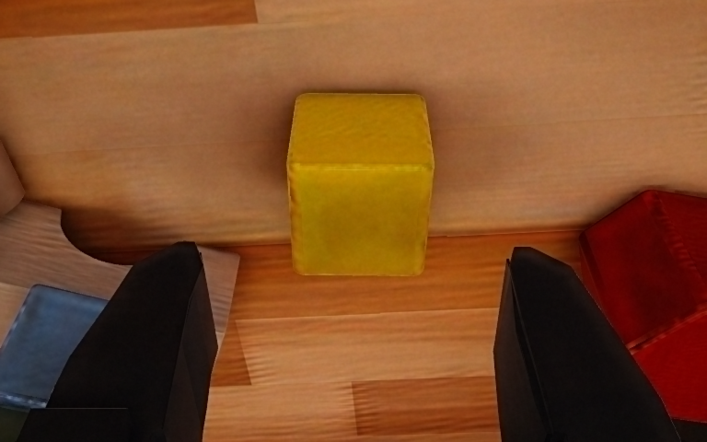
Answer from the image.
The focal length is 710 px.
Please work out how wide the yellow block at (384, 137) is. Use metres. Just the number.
0.028
